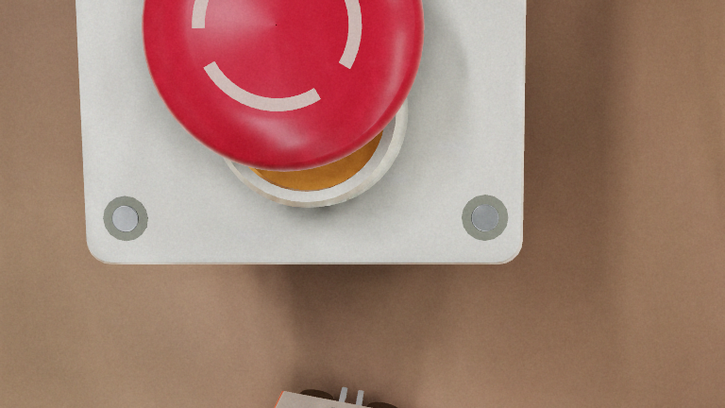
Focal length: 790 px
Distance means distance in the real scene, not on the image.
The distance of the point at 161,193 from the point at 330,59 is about 40 mm.
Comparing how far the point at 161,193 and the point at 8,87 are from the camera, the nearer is the point at 161,193.
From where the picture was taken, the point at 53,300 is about 198 mm away.
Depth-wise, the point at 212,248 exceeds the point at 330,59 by 24 mm.
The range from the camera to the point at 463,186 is 124 mm.
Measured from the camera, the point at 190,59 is 105 mm away.
